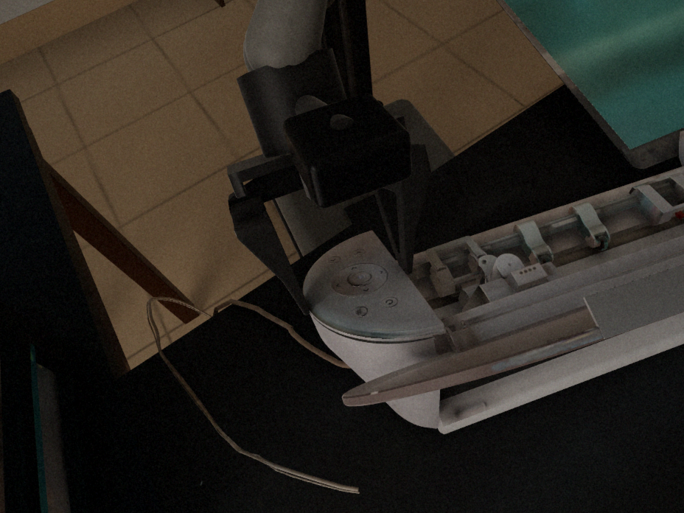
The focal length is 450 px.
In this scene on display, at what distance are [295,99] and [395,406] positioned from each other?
0.209 metres

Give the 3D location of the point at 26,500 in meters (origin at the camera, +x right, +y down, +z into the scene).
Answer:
(-0.193, 0.149, 0.279)

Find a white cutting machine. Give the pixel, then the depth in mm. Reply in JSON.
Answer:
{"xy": [660, 259], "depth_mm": 275}

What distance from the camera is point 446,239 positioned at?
429 millimetres

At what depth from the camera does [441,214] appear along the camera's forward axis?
44.3cm

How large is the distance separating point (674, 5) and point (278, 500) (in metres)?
0.628

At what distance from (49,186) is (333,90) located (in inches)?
18.69

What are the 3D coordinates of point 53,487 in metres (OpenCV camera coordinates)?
(-0.208, 0.167, 0.328)

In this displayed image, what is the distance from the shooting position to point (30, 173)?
551mm

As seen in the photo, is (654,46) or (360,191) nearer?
(360,191)

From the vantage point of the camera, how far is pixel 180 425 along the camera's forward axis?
1.229ft

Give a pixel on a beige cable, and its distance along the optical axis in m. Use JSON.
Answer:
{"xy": [236, 302], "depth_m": 0.409}

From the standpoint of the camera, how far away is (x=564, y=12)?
0.497 meters

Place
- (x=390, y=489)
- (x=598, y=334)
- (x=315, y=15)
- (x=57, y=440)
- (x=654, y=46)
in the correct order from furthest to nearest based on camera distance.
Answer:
(x=654, y=46)
(x=57, y=440)
(x=390, y=489)
(x=315, y=15)
(x=598, y=334)

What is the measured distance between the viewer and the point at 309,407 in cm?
36.9

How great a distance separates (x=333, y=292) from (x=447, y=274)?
0.303ft

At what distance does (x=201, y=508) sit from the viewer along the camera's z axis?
1.124ft

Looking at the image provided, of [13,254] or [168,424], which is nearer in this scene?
[168,424]

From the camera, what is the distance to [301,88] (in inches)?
9.09
